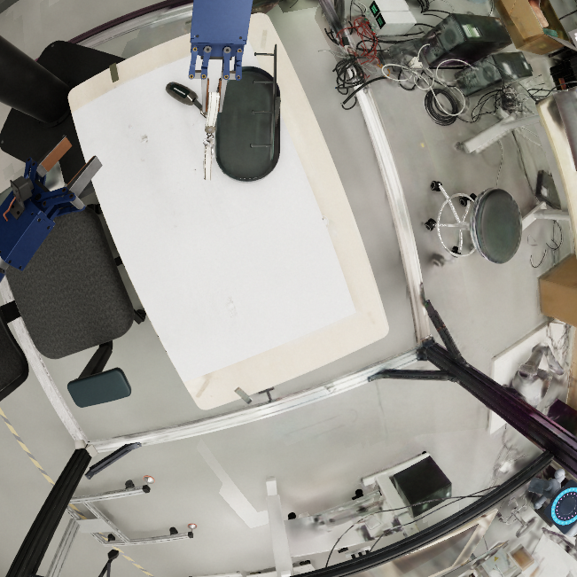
Find the distance between the dark key fob at <182, 93> and the camera. Report lengths in mm. Leave out the unit.
624

How far back from the lens is the power supply at <384, 26> in mm? Leave out the unit.
1101

Quick one: the black holder at <252, 155> nearer the lens than the stool at <493, 238>? True or false?
true

What's the range from the camera to the surface at <361, 308> in mm? Leave out the unit.
850

Between the dark key fob at <182, 93> and the power supply at <384, 26>, what's the distance in mm? Leave out the unit.
1186

Which object lies further away from the lens, the surface at <269, 91> or the surface at <463, 154>?
surface at <463, 154>

